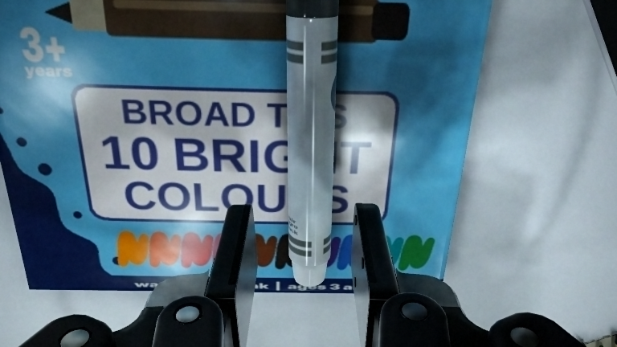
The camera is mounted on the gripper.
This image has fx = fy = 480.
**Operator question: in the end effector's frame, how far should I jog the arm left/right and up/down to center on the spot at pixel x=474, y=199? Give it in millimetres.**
right by 68 mm, down by 23 mm

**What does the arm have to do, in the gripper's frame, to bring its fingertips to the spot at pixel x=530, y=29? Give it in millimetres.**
right by 78 mm, up by 43 mm, forward by 60 mm

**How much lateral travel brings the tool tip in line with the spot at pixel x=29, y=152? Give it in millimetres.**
left by 93 mm

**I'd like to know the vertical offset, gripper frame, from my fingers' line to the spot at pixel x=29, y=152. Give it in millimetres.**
up by 7 mm

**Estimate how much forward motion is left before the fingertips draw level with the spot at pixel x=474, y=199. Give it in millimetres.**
56 mm

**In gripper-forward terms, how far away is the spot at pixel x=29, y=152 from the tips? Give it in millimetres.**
37 mm

